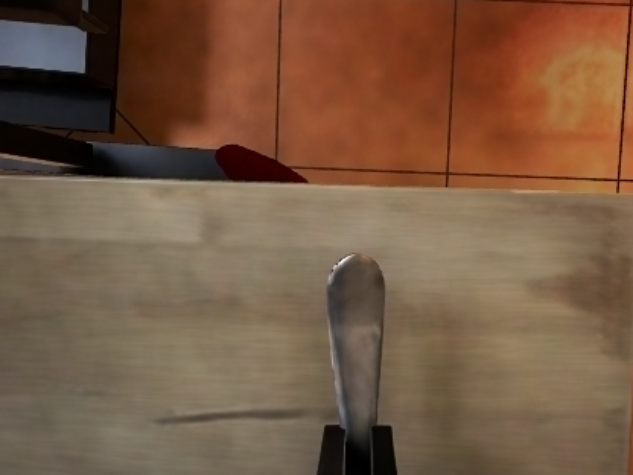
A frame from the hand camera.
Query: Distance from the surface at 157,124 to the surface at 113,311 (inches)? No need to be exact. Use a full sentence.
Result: The vector from the surface at 113,311 to the surface at 157,124 has a length of 40 inches.
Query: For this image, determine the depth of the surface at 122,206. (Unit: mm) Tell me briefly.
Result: The depth of the surface at 122,206 is 232 millimeters.
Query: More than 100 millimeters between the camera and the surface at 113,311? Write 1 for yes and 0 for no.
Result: 1
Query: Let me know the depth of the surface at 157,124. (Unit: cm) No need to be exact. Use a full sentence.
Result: The distance between the lens and the surface at 157,124 is 117 centimeters.
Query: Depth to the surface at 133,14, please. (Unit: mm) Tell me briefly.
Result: The depth of the surface at 133,14 is 1166 millimeters.
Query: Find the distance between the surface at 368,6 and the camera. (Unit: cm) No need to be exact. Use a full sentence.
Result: In camera coordinates, the surface at 368,6 has a depth of 112 centimeters.
